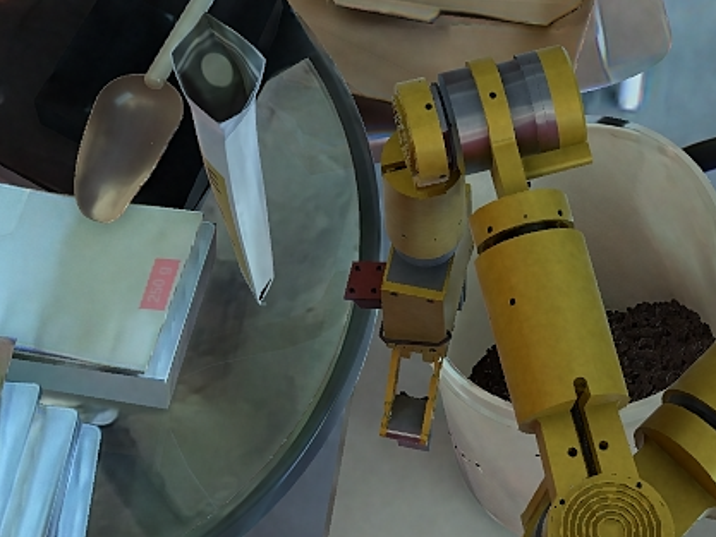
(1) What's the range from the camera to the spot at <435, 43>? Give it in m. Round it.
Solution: 3.1
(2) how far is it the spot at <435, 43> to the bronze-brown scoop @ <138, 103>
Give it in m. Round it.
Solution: 0.3
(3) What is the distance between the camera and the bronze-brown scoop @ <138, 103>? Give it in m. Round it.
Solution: 2.9
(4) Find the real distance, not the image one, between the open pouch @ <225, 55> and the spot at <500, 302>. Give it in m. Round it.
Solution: 0.4
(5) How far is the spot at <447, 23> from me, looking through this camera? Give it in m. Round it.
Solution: 3.1
